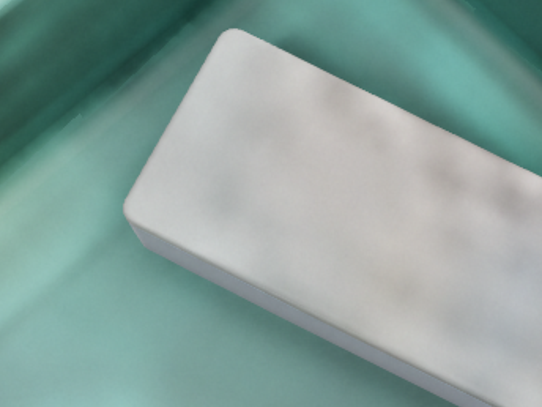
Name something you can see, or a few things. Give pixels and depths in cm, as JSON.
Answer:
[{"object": "grey block", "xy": [267, 183], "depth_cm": 24.1}]

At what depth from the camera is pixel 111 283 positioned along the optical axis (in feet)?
0.887

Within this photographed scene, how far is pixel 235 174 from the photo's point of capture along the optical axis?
242 mm

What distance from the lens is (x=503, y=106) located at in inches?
11.05

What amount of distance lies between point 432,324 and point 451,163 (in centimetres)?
3.8

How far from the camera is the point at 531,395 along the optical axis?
22.9 cm

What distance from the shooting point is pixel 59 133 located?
0.277 m

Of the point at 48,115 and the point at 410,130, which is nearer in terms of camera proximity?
the point at 410,130

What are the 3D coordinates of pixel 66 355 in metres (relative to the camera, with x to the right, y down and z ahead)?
(-0.051, 0.038, 0.266)

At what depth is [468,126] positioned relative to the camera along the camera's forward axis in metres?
0.279

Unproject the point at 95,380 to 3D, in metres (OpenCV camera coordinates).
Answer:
(-0.044, 0.044, 0.264)

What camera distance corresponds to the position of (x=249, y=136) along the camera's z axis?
24.4 cm

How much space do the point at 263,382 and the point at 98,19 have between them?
9.7 centimetres

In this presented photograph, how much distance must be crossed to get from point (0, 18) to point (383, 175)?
3.56 inches

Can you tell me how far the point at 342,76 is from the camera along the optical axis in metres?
0.283

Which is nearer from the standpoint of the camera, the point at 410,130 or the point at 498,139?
the point at 410,130

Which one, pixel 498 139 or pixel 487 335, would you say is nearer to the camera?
pixel 487 335

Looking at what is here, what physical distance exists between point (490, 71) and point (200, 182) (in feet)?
0.303
